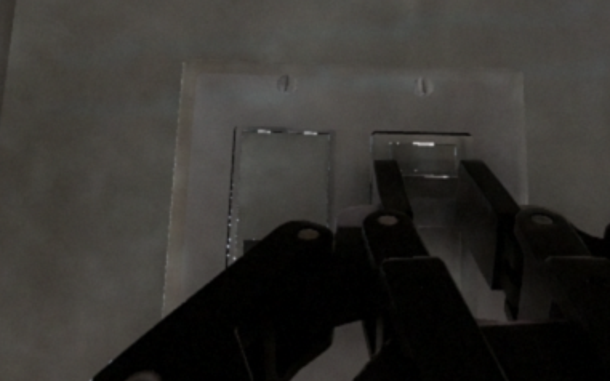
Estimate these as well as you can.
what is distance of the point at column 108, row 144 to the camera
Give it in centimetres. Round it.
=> Estimated at 18 centimetres.
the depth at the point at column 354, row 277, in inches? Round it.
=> That's 5 inches.
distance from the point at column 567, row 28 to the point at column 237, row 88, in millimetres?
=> roughly 119 millimetres
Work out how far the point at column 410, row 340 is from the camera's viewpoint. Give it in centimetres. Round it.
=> Close to 8 centimetres.
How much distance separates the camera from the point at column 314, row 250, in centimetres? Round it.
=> 11 centimetres, roughly.
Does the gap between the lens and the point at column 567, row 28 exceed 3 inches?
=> Yes.
